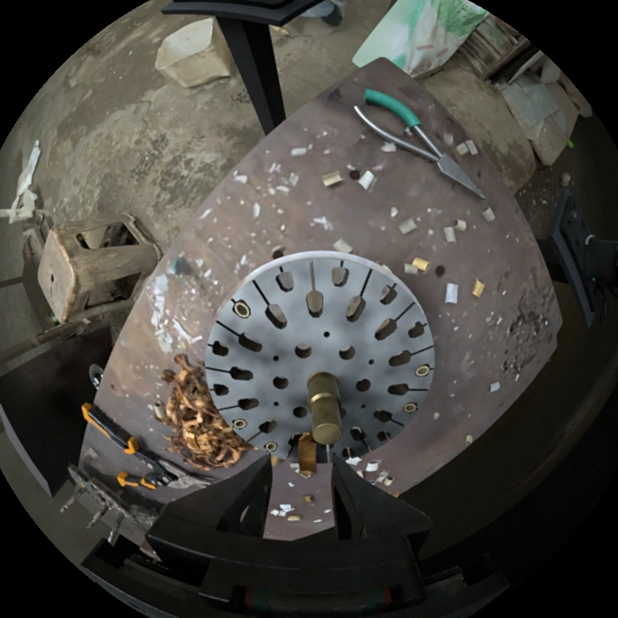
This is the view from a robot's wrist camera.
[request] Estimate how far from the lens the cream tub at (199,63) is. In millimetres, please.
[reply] It's 494 mm away.
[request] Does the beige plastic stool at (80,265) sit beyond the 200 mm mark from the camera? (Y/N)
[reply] Y.
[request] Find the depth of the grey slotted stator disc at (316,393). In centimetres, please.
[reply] That's 10.0 cm.
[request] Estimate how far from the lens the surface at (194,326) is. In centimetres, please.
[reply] That's 21.3 cm.
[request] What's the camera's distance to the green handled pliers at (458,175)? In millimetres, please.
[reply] Roughly 167 mm.
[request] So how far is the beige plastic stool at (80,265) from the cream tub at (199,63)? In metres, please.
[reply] Estimated: 0.847 m.
